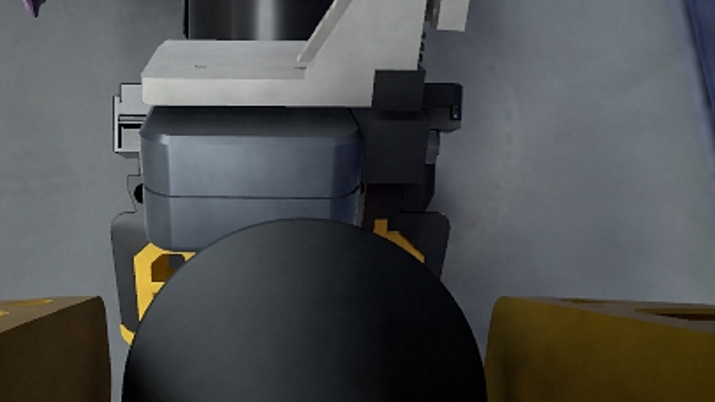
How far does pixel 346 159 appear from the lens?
120mm

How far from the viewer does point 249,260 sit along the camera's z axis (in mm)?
74

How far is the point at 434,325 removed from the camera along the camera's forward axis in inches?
3.02

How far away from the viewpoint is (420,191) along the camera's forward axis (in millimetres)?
187

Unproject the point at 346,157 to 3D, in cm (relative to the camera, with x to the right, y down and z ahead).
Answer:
(-0.3, -0.8, 12.0)

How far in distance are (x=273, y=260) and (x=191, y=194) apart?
4.8 cm

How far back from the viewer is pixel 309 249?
76mm

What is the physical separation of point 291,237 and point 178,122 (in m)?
0.06

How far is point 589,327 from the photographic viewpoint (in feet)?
0.20

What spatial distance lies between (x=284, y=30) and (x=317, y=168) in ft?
0.27

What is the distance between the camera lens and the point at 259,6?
186mm

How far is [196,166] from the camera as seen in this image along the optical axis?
115mm

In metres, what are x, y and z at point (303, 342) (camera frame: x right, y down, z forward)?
(-0.006, 0.016, 0.073)

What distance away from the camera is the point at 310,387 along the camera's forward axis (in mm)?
73

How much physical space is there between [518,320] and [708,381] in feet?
0.10

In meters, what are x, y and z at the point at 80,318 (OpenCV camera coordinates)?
(-0.029, 0.012, 0.063)
